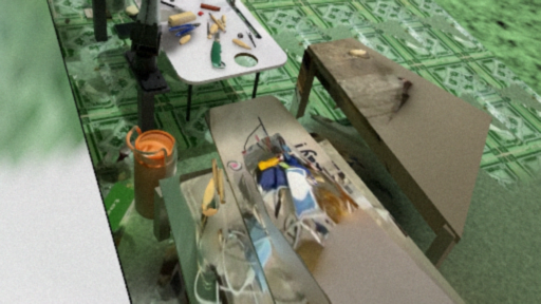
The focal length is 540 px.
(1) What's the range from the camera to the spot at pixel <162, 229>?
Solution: 4.9 feet
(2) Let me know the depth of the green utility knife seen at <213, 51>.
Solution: 5.8 feet
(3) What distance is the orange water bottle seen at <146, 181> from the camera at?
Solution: 4.8 feet
